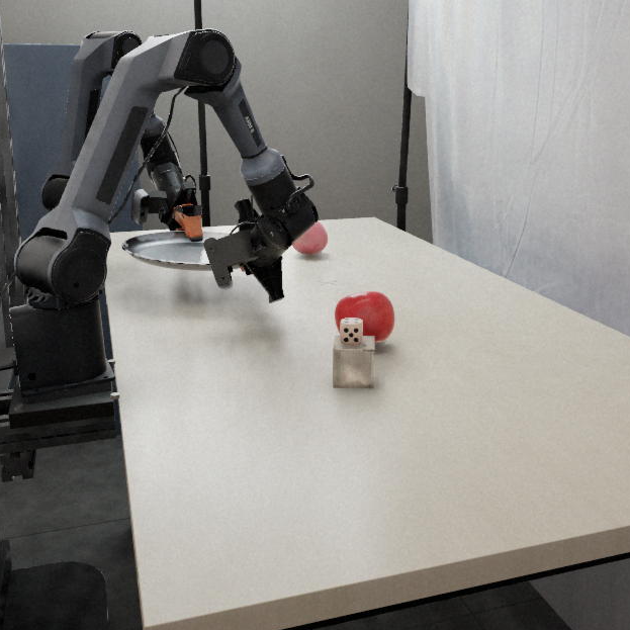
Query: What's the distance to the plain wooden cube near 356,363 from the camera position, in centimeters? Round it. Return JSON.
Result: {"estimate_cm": 89}
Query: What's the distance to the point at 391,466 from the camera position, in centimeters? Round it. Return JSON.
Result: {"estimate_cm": 73}
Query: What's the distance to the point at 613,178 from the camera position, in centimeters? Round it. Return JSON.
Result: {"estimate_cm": 117}
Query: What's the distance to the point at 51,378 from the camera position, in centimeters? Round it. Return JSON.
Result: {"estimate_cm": 82}
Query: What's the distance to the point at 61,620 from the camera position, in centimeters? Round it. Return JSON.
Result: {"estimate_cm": 138}
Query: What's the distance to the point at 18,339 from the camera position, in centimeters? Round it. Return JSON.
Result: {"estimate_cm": 80}
